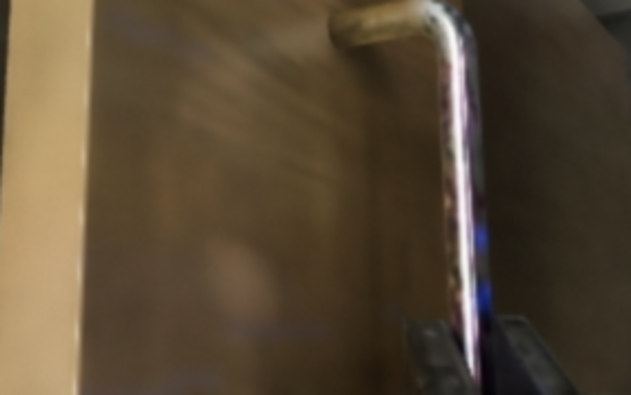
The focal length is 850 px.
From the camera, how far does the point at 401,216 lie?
208 mm

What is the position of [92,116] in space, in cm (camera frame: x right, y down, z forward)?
(-3.3, -1.2, 12.2)

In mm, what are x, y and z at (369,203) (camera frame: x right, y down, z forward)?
(12, 1, 195)

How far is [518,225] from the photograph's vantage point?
0.475 meters

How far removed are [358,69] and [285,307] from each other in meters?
0.063

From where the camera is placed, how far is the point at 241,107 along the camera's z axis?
0.154m

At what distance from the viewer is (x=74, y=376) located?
117mm

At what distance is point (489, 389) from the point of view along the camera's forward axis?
0.527 feet

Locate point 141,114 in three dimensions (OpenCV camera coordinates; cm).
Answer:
(-2.7, -1.3, 13.1)

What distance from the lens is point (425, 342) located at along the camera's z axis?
15.7 centimetres

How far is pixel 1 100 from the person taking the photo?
0.324 meters

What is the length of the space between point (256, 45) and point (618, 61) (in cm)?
66.5

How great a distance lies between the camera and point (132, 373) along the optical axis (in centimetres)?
12.6

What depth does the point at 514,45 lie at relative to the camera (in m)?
0.499

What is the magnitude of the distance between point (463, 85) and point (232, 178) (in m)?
0.051
